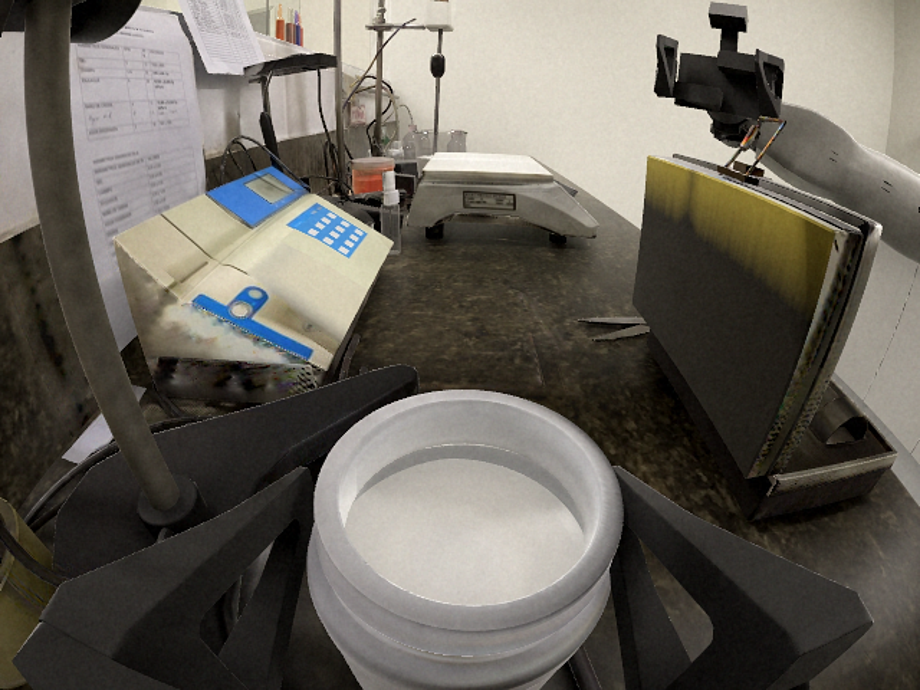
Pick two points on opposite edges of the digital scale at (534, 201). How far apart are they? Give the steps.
True size: about 26.6 cm
Edge pixels: (409, 205), (593, 217)
Size in pixels = sqrt((593 - 409)^2 + (217 - 205)^2) = 184 px
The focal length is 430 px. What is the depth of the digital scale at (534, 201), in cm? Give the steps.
Depth = focal length * true size / size in pixels = 430 * 26.6 / 184 = 62.2 cm
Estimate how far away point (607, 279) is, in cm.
51.3
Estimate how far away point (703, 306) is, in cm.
22.6
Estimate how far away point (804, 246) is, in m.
0.133
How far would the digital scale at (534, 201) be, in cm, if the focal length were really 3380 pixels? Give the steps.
Depth = focal length * true size / size in pixels = 3380 * 26.6 / 184 = 488.6 cm
